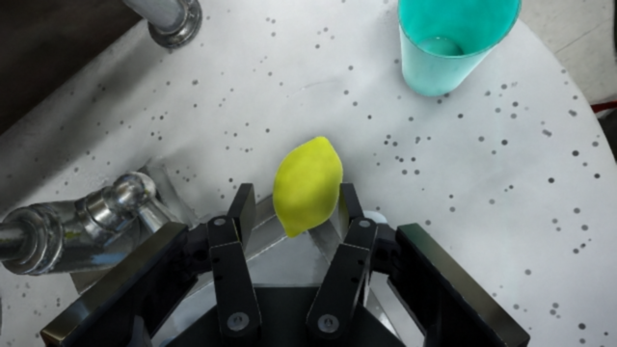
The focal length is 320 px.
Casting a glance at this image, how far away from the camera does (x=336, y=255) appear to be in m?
0.112

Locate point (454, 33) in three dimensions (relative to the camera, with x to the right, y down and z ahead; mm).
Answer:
(85, -82, 188)

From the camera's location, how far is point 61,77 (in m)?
0.258

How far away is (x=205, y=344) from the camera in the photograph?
93mm

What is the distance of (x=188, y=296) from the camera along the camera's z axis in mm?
295

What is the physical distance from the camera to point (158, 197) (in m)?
0.214

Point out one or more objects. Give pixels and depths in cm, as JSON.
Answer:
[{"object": "tap lever", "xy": [129, 186], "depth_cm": 17.9}, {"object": "yellow lemon", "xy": [299, 184], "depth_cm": 17.4}]

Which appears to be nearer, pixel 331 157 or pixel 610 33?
pixel 331 157

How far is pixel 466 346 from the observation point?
0.090 metres

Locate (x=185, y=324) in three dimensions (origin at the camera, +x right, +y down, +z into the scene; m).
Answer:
(-0.112, 0.138, 0.294)

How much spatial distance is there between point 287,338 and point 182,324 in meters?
0.244

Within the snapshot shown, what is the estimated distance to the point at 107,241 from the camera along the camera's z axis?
0.188 m

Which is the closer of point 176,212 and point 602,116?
point 176,212

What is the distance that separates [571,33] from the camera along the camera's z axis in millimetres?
690

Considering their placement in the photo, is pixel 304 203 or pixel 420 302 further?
pixel 304 203

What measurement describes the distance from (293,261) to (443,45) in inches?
7.77

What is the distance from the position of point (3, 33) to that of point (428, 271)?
0.284m

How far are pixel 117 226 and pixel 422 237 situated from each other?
0.166 m
